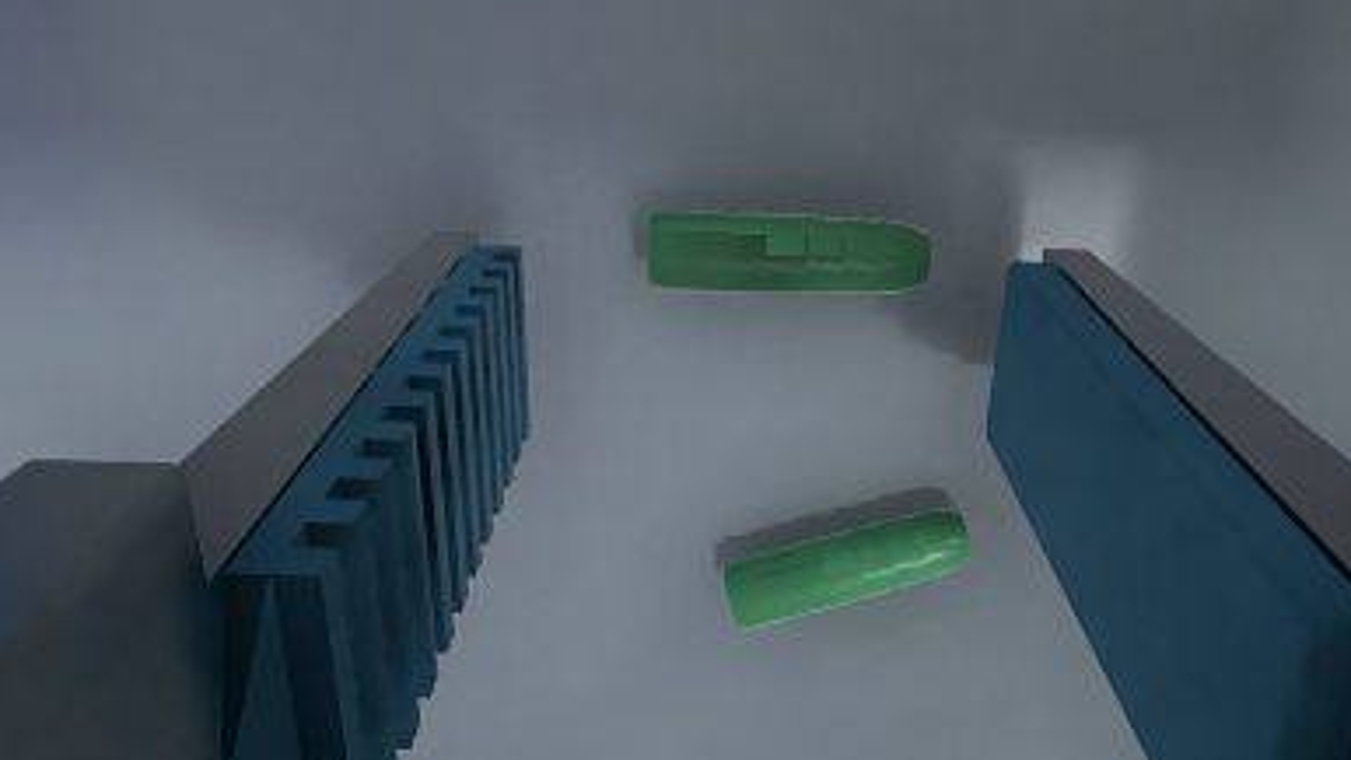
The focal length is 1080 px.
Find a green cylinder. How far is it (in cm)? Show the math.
Pixel: (722, 243)
Edges: (647, 252), (931, 252)
Span in pixels = 931 − 647 = 284 px
Physical span ≈ 2.4 cm
Distance from the camera = focal length × physical span ÷ span in pixels = 1080 × 2.4 ÷ 284 = 9.1 cm
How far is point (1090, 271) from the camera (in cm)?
8.1
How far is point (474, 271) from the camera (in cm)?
7.8
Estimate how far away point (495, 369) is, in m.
0.07
